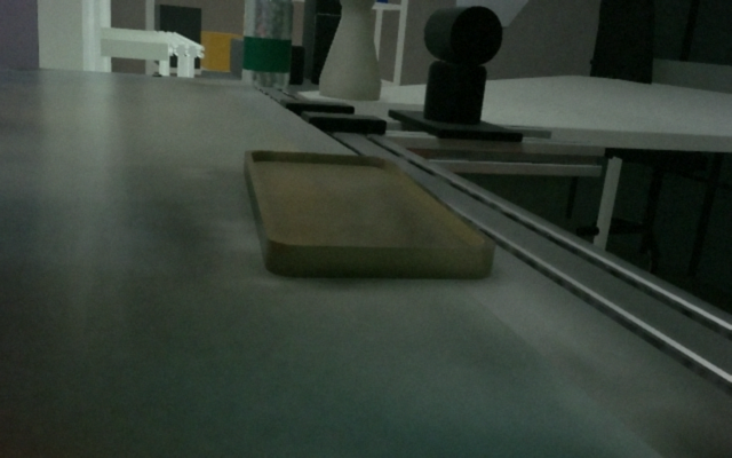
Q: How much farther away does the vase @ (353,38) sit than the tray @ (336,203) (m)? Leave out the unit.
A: 0.716
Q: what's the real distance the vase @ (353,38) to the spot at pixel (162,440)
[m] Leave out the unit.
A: 0.929
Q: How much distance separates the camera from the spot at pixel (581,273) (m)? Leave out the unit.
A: 0.261
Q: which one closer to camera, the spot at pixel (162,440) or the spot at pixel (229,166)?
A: spot at pixel (162,440)
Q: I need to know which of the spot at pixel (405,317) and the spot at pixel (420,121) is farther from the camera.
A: spot at pixel (420,121)
